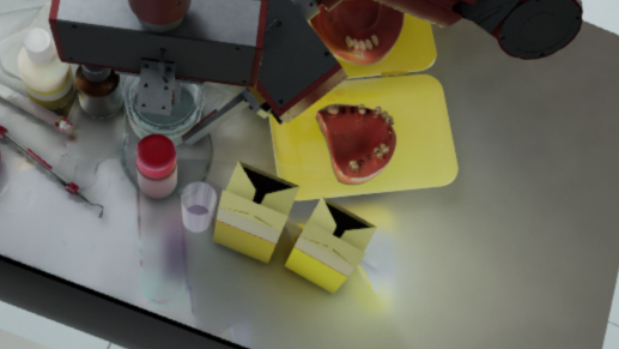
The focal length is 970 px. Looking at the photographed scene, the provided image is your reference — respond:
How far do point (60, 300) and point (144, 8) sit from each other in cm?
46.1

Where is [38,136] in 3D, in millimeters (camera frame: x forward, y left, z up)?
(910, 255, 36)

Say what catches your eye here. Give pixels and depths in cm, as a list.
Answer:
- metal dental instrument (71, 185): 88.9 cm
- translucent purple cup (201, 192): 87.2 cm
- yellow carton (334, 246): 78.1 cm

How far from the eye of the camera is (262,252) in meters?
0.872

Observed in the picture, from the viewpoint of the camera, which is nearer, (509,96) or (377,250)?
(377,250)

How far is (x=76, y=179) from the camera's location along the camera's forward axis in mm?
902

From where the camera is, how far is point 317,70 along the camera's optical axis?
876 mm

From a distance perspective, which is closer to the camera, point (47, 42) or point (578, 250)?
point (47, 42)

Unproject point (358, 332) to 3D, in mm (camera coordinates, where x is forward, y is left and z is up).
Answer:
(894, -45, -146)

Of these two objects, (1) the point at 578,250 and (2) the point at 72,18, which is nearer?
(2) the point at 72,18

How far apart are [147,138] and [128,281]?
13.6 cm

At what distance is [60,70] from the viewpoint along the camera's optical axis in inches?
33.83

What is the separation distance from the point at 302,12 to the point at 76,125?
0.784ft

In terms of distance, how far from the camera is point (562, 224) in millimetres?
955

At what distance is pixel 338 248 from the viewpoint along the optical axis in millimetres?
781

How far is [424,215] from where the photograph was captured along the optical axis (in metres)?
0.938

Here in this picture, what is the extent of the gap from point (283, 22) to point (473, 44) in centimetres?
22.5

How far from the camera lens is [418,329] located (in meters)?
0.903
